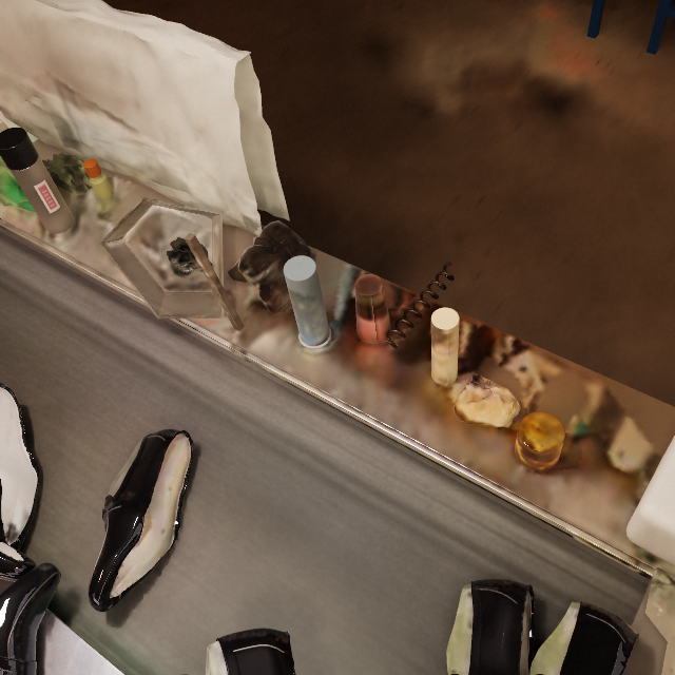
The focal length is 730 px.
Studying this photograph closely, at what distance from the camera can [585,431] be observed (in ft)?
3.538

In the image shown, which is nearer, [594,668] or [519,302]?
[594,668]

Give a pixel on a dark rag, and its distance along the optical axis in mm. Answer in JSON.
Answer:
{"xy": [266, 252], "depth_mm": 1255}

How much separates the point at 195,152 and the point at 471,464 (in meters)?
0.713

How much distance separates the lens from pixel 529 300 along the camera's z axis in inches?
83.72

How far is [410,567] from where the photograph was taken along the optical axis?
99.7 centimetres

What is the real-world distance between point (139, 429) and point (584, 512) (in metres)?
0.686

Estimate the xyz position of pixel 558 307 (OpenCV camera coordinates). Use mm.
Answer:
(635, -86, 2100)

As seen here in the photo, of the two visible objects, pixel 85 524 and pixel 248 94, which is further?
pixel 248 94

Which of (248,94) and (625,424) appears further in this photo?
(248,94)

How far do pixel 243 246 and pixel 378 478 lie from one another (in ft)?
1.765

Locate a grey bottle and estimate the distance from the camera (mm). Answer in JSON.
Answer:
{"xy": [19, 153], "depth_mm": 1293}

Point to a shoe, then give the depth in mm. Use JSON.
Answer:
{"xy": [162, 463], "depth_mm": 1064}

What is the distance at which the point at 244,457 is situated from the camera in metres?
1.124

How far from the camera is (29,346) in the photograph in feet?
4.267

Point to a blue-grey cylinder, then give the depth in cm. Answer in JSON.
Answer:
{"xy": [311, 315], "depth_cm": 115.0}

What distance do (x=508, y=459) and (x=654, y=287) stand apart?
1272 millimetres

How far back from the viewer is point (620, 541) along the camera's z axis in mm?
980

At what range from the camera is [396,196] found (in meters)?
2.436

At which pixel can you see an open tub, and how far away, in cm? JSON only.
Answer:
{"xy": [162, 290], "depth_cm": 132.8}

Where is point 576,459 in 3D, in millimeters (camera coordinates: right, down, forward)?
(345, 176, 1055)

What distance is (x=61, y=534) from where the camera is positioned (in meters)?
1.083
